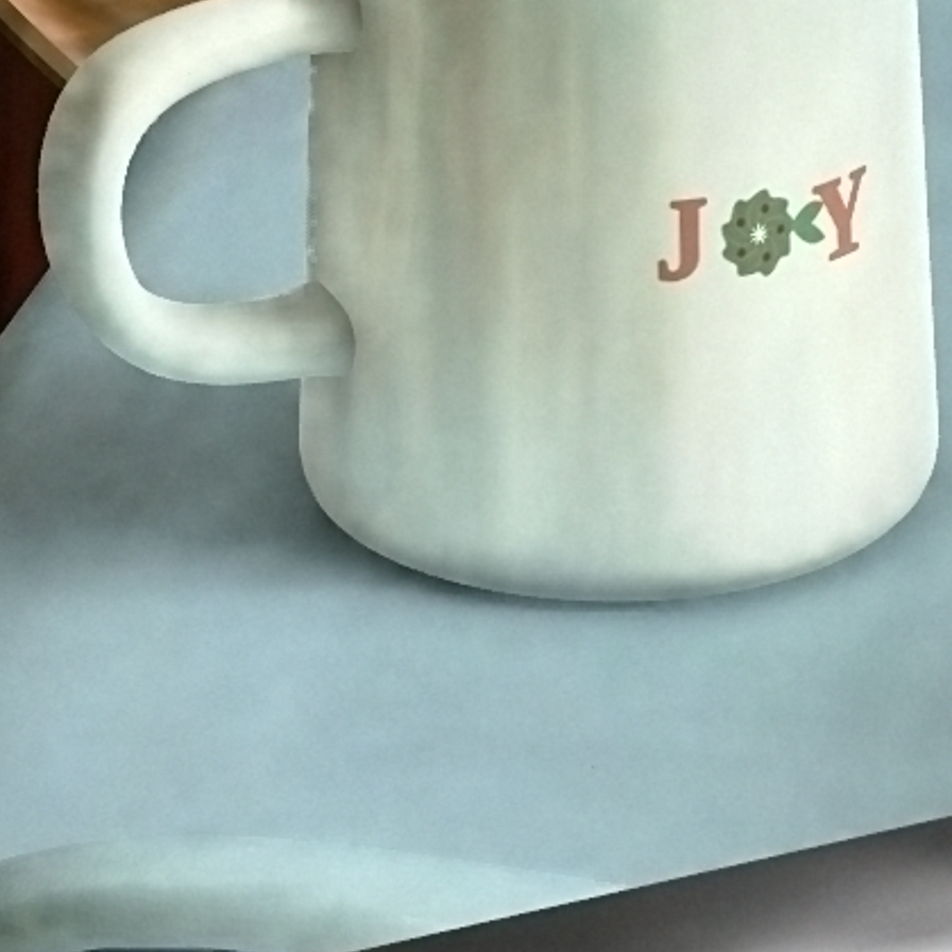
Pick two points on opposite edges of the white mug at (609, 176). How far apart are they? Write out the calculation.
True span ≈ 13.3 cm
Edges: (38, 206), (924, 161)
Span in the image = √((924 − 38)² + (206 − 161)²) = 887 px
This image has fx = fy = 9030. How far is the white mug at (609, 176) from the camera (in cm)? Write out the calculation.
Distance from the camera = focal length × true span / span in the image = 9030 × 13.3 / 887 = 135.4 cm
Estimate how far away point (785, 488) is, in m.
1.34
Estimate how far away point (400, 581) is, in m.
1.35
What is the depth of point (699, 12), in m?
1.31
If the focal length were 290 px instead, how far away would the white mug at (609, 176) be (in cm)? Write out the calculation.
Distance from the camera = focal length × true span / span in the image = 290 × 13.3 / 887 = 4.3 cm
